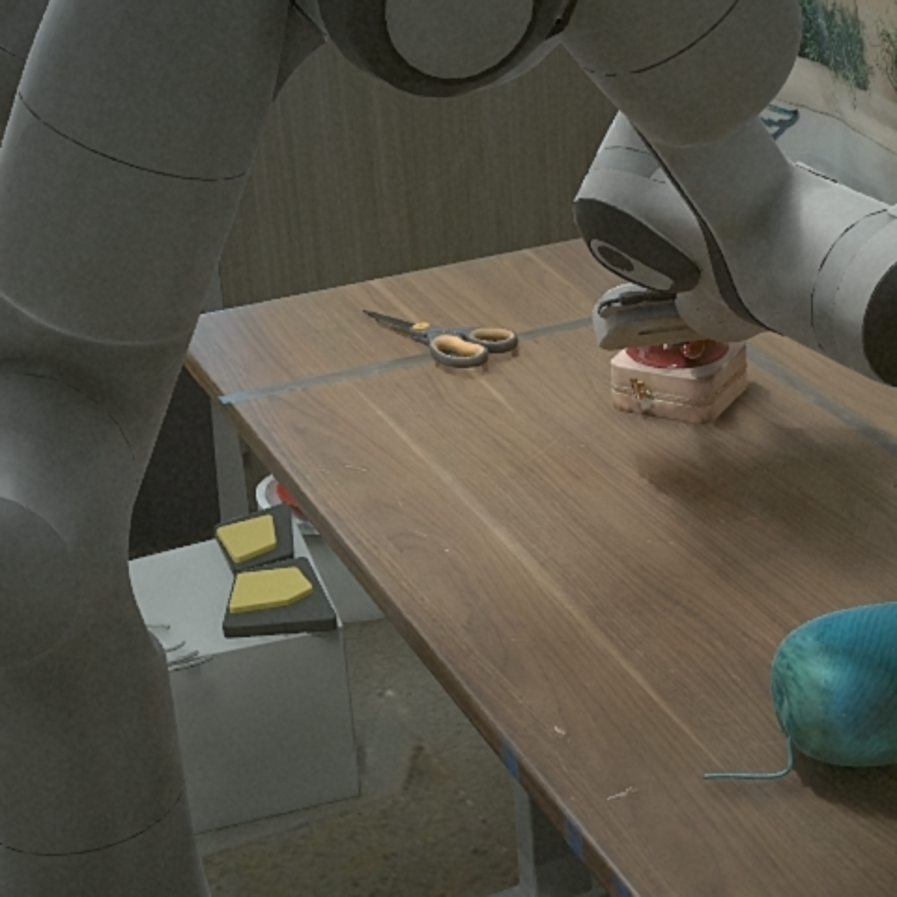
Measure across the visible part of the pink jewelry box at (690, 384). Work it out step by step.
Physical span ≈ 12.6 cm
Opposite edges: (611, 391), (747, 380)
Span in the image = √((747 − 611)² + (391 − 380)²) = 136 px
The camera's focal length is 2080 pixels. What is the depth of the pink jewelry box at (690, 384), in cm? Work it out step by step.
Depth = focal length × physical span / span in the image = 2080 × 12.6 / 136 = 192.7 cm
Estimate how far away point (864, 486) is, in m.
1.715
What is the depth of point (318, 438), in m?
1.837
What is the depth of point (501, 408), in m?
1.879
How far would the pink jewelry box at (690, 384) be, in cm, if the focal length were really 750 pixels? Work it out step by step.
Depth = focal length × physical span / span in the image = 750 × 12.6 / 136 = 69.5 cm
